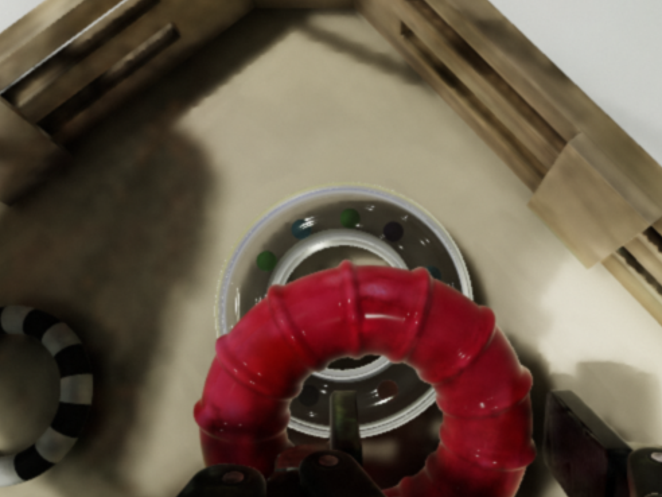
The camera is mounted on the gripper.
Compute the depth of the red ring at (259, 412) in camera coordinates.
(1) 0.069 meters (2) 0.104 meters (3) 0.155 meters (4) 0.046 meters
3
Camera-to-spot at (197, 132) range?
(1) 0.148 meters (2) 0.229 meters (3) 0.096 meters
2
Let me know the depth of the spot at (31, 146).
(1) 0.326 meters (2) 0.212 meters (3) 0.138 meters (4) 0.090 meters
2
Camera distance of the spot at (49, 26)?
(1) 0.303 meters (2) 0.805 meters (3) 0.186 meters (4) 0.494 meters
3
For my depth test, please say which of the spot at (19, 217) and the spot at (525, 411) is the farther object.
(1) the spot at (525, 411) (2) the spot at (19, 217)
2
